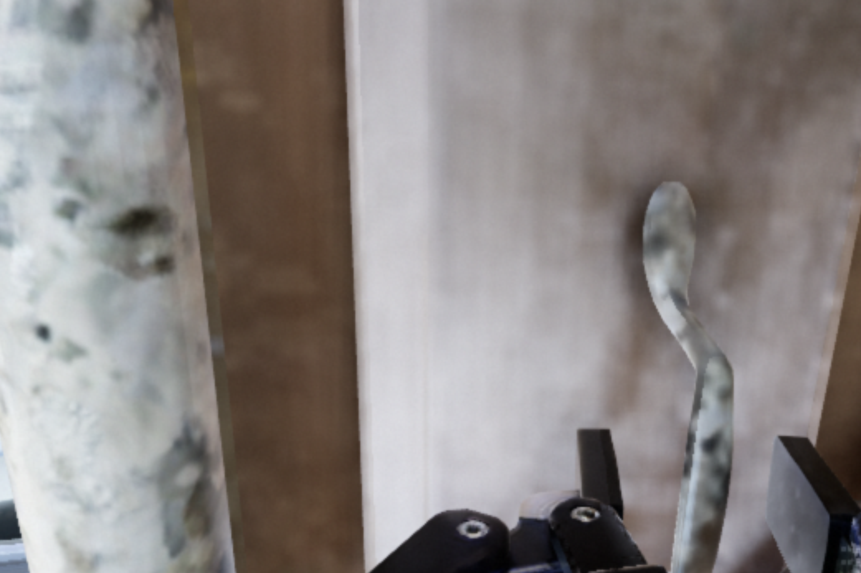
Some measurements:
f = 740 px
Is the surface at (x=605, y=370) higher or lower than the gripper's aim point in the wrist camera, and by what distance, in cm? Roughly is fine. 2 centimetres up in the tool frame.
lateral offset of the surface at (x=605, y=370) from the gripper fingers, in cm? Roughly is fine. About 2 centimetres left, I think.
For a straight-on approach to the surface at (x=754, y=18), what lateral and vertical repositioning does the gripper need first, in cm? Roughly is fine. Go 1 centimetre right and 10 centimetres up.
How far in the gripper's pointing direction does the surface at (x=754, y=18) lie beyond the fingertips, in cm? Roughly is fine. 2 centimetres ahead.
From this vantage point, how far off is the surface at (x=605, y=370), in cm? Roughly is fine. I'd say 18 centimetres.
